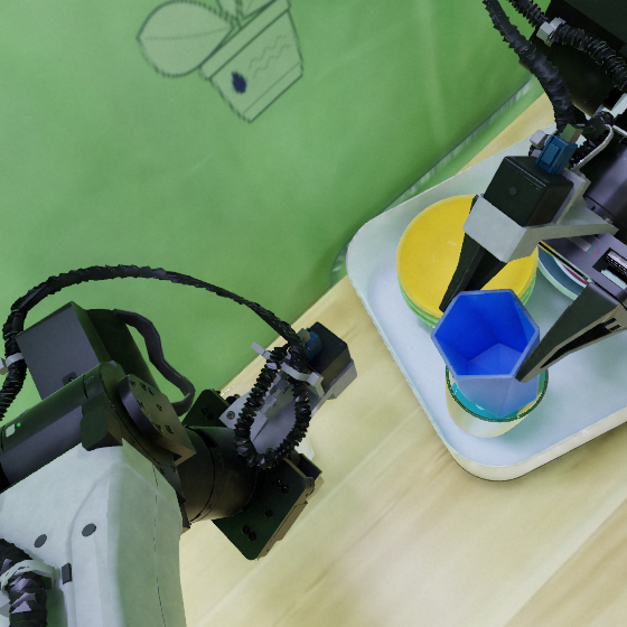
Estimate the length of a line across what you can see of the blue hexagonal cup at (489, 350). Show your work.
Actual size ≈ 6.1 cm
Edges: (450, 372), (536, 324)
Size in pixels = √((536 − 450)² + (372 − 324)²) = 98 px
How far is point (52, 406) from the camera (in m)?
0.283
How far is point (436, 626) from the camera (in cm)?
52.7
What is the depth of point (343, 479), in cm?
59.4
